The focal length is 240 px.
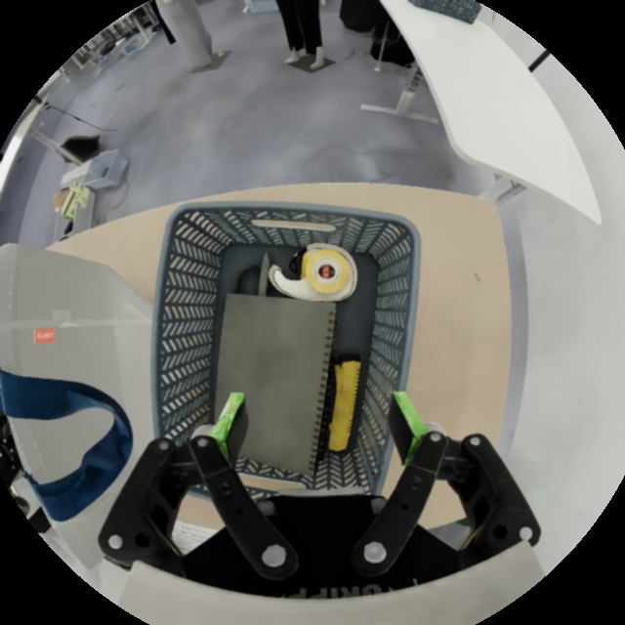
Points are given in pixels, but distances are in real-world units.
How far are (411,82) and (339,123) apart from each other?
548 mm

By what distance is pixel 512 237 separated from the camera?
1.170 metres

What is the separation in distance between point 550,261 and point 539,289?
0.658 feet

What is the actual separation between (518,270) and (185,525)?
207.2 cm

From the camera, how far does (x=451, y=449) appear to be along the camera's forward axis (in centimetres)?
8.0

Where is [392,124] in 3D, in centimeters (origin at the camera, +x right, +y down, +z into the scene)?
(52.4, -123.7, 120.3)

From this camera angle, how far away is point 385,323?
0.253m

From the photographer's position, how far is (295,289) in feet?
0.936

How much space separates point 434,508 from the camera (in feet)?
0.983

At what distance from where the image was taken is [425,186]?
1193mm

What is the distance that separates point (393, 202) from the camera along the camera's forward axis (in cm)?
31.1

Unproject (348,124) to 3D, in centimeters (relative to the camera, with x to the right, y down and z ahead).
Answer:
(22.7, -119.6, 121.1)

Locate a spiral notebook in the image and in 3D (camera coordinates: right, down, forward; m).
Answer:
(270, 351), at (-0.048, 0.044, 0.271)

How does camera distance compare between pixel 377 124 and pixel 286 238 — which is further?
pixel 377 124

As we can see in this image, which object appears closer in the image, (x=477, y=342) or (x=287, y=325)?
(x=287, y=325)

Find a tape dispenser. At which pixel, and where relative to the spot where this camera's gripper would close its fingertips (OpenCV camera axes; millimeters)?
(341,265), offset (28, -104, 126)

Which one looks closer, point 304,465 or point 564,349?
point 304,465

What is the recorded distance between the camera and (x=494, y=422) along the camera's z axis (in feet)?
0.985

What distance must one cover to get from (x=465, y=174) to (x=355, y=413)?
1.653 meters
